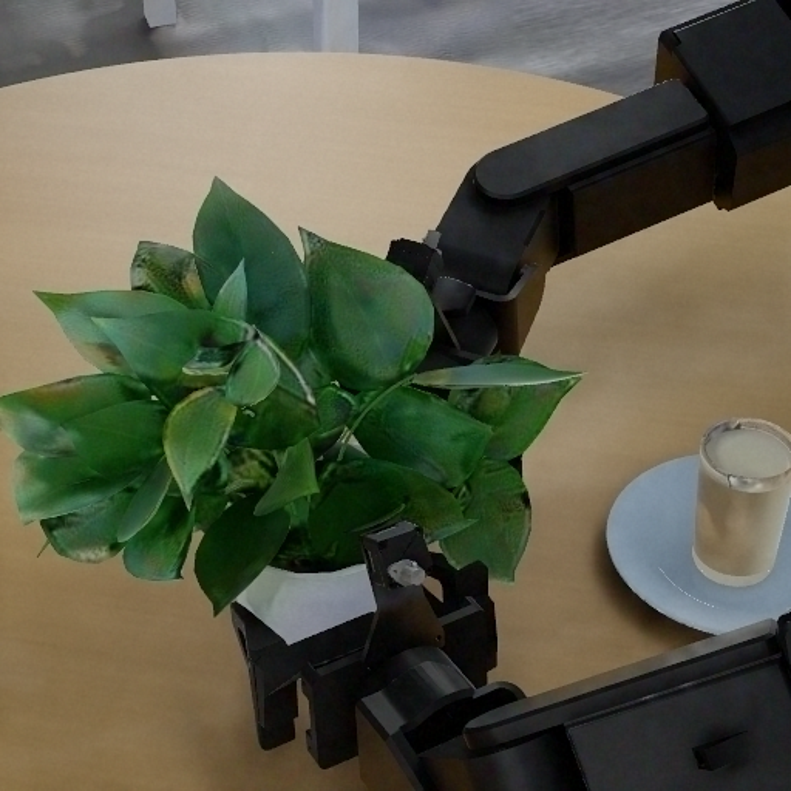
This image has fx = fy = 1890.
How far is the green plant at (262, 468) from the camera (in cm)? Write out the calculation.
Real size ≈ 19.7 cm
Edge pixels: (213, 609), (341, 244)
Size in the image = √((341 − 213)² + (609 − 244)²) = 387 px
Depth = focal length × real size ÷ size in the image = 1890 × 19.7 ÷ 387 = 96.2 cm
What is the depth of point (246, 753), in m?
1.007
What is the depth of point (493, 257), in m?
1.126
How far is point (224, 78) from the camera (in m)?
1.570
